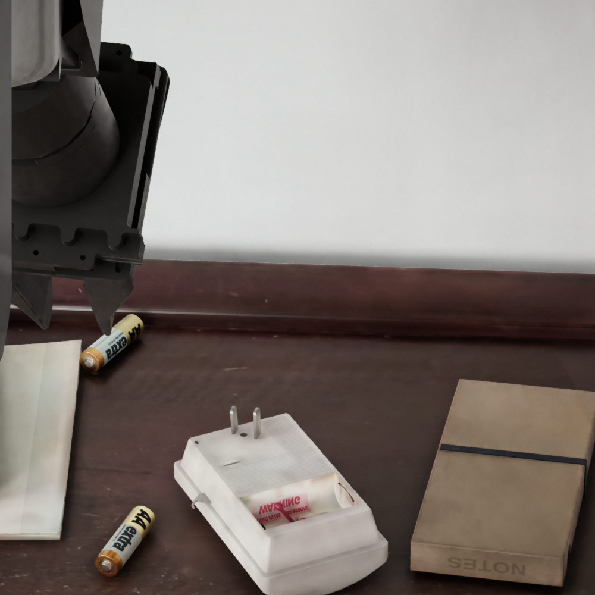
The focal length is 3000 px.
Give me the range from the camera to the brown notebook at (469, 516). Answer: 1.57 m
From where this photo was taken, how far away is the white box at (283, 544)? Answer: 1.53 m
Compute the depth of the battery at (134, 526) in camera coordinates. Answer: 1.58 m
